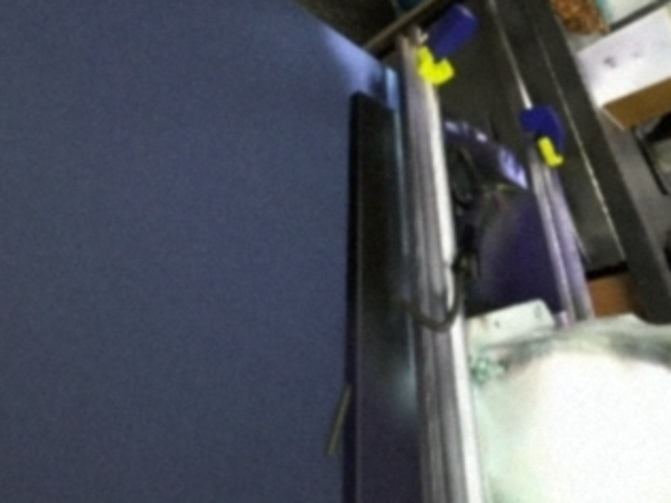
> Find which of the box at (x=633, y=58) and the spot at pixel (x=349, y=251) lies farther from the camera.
box at (x=633, y=58)
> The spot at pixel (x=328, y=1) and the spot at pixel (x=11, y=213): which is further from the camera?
spot at pixel (x=328, y=1)
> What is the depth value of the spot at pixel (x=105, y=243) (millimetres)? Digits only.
196
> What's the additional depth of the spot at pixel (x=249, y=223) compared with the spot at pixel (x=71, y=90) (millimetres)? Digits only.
42
